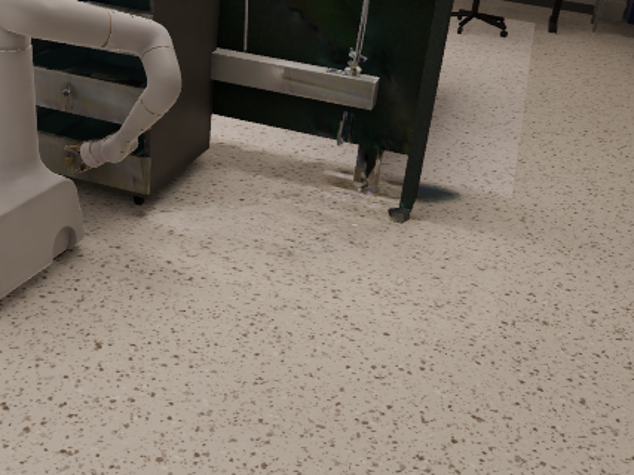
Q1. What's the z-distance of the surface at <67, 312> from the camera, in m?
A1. 2.26

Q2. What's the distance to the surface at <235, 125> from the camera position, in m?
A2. 3.84

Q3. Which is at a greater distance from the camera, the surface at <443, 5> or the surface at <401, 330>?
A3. surface at <443, 5>

